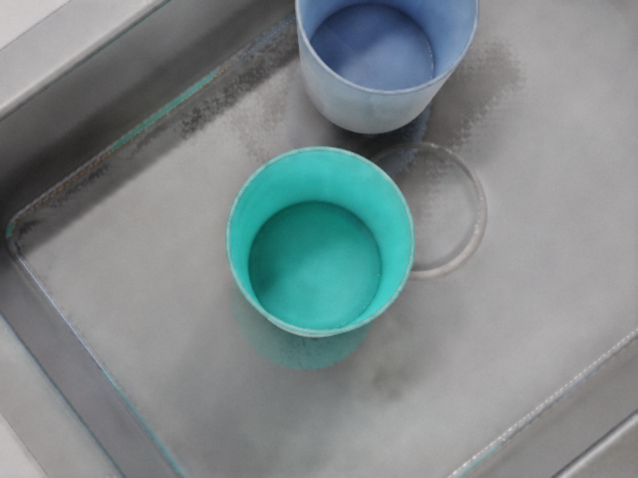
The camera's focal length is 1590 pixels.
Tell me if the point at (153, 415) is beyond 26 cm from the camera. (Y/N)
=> Y.
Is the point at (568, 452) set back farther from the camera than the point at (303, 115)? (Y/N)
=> N.
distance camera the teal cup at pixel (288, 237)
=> 47.0 cm.
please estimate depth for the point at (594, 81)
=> 48.3 cm.
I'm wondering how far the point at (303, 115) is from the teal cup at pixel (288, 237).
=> 3.8 cm.
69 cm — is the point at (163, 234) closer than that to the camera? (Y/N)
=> Y.
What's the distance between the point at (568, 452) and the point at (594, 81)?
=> 12.8 cm.
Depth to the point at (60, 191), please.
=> 47.1 cm.
